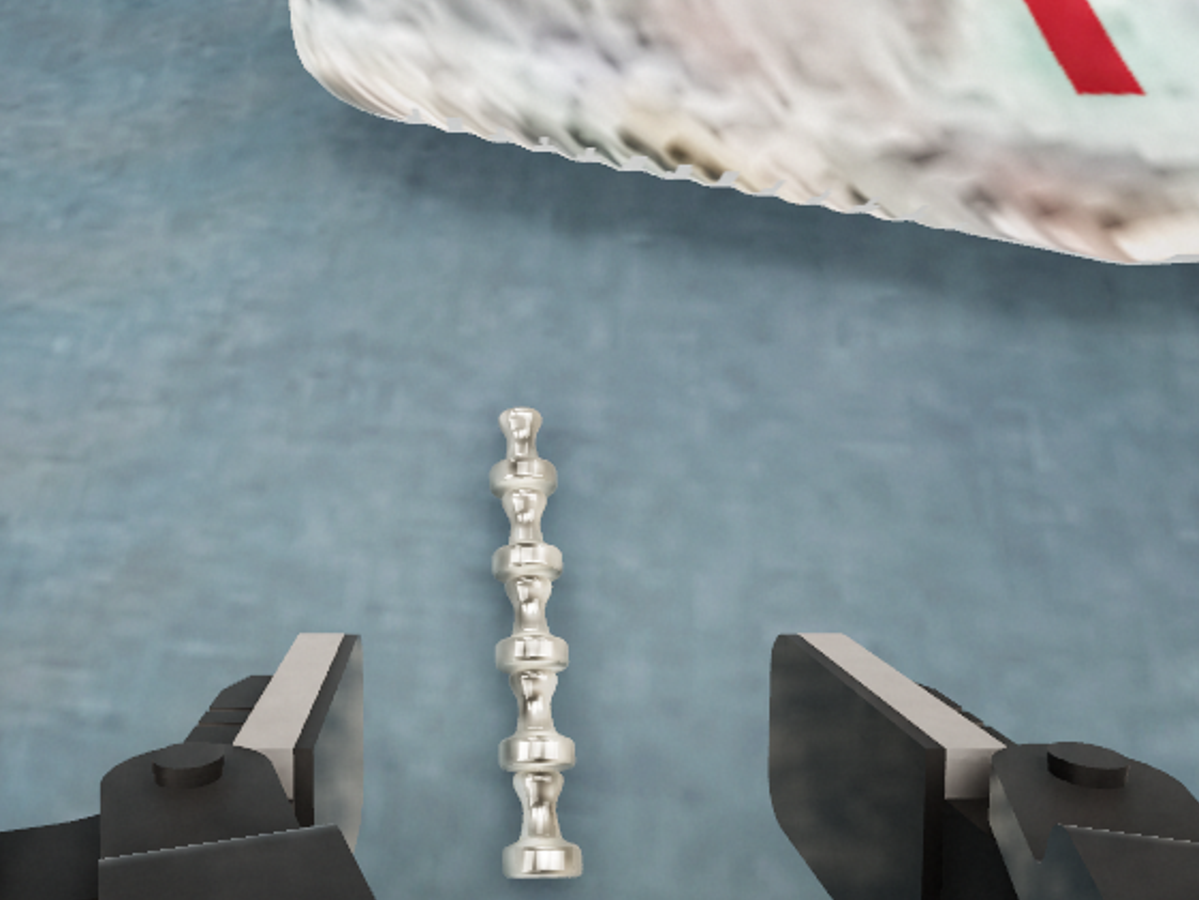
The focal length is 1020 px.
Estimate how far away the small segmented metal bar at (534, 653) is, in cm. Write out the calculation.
Physical size ≈ 7.8 cm
Edges: (525, 408), (543, 878)
Size in pixels = √((543 - 525)² + (878 - 408)²) = 470 px
Distance from the camera = focal length × physical size / size in pixels = 1020 × 7.8 / 470 = 16.9 cm
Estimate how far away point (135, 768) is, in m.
0.07
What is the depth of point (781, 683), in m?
0.11
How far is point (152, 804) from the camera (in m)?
0.07
